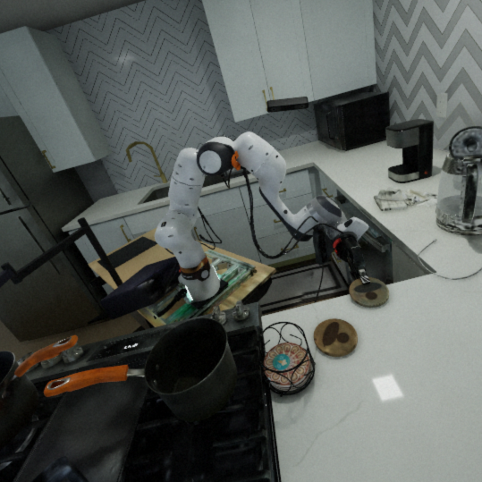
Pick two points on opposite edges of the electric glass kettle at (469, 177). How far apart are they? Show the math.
Physical size ≈ 30.4 cm
Opposite edges: (464, 229), (475, 126)
Size in pixels = √((475 − 464)² + (229 − 126)²) = 104 px
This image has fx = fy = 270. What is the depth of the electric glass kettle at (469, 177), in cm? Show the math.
Depth = focal length × physical size / size in pixels = 270 × 30.4 / 104 = 78.9 cm
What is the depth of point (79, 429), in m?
0.570
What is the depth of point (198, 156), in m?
0.805
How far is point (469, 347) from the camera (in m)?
0.544
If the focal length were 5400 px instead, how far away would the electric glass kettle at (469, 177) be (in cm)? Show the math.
Depth = focal length × physical size / size in pixels = 5400 × 30.4 / 104 = 1578.5 cm
